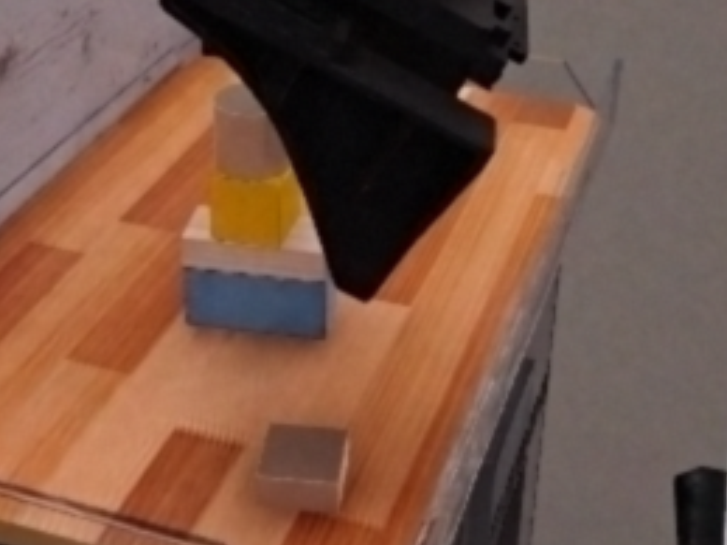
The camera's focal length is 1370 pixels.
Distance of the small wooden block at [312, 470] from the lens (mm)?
Approximately 481 mm

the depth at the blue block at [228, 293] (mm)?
Approximately 565 mm

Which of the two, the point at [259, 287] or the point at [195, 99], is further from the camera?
The point at [195, 99]

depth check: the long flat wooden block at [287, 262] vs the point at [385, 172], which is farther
The long flat wooden block at [287, 262]

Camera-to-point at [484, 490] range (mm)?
Approximately 640 mm

